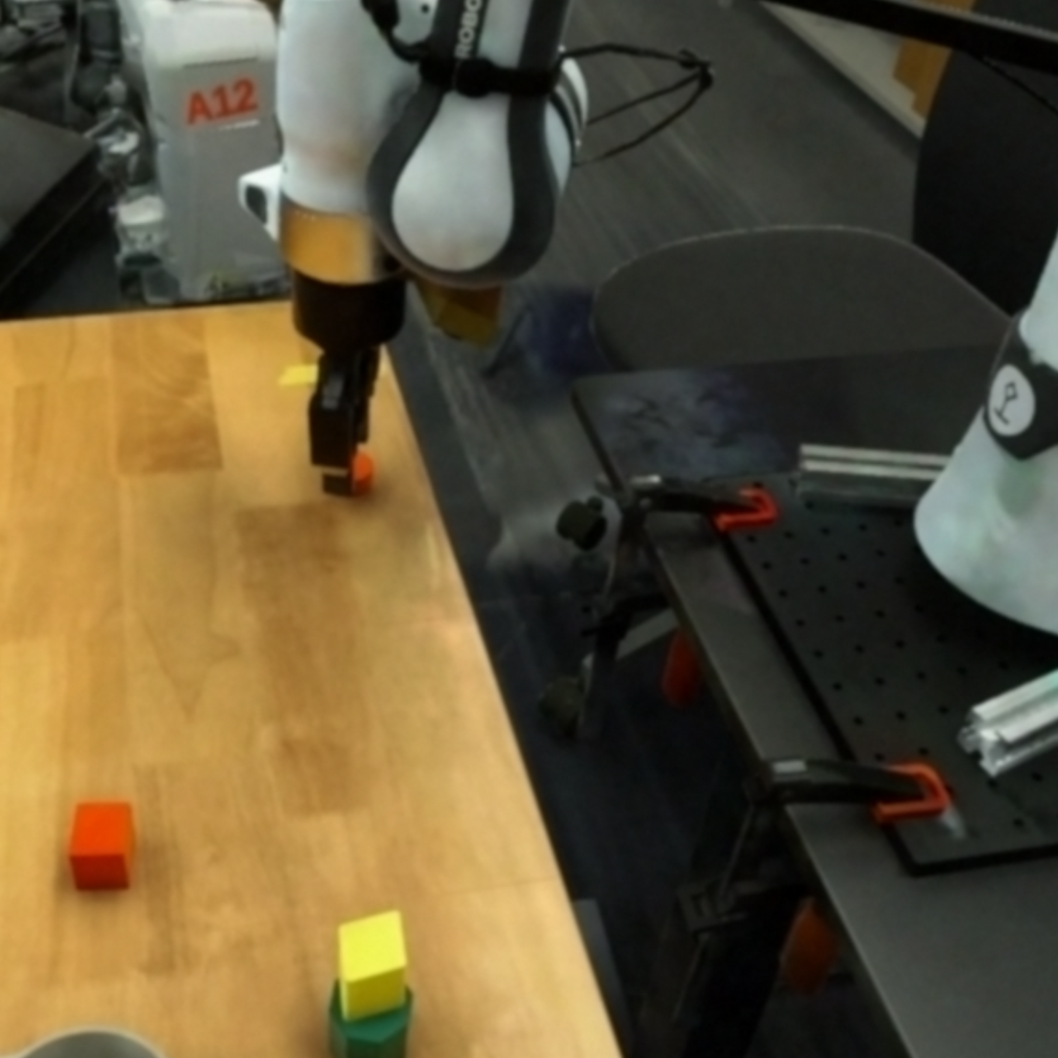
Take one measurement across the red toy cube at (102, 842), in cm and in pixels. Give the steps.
Physical size ≈ 4.5 cm
Edges: (102, 801), (102, 890)
Size in the image = 890 - 801 = 89 px
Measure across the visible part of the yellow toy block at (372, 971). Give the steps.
Physical size ≈ 4.3 cm
Edges: (367, 918), (377, 1013)
Size in the image = √((377 - 367)² + (1013 - 918)²) = 96 px
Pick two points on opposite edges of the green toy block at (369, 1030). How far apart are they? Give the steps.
Physical size ≈ 3.7 cm
Edges: (328, 1027), (409, 1034)
Size in the image = √((409 - 328)² + (1034 - 1027)²) = 81 px
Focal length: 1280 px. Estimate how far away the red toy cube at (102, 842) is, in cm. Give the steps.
Distance from the camera = focal length × physical size / size in the image = 1280 × 4.5 / 89 = 64.7 cm
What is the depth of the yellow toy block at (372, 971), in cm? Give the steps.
Distance from the camera = focal length × physical size / size in the image = 1280 × 4.3 / 96 = 57.3 cm
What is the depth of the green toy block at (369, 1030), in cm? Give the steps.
Distance from the camera = focal length × physical size / size in the image = 1280 × 3.7 / 81 = 58.5 cm
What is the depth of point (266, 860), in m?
0.693
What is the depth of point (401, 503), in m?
0.928
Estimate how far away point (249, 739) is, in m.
0.756
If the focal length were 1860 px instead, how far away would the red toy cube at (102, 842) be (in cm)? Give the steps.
Distance from the camera = focal length × physical size / size in the image = 1860 × 4.5 / 89 = 94.0 cm
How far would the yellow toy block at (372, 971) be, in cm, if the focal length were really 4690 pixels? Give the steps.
Distance from the camera = focal length × physical size / size in the image = 4690 × 4.3 / 96 = 210.1 cm
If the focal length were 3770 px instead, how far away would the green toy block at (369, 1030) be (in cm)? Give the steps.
Distance from the camera = focal length × physical size / size in the image = 3770 × 3.7 / 81 = 172.2 cm
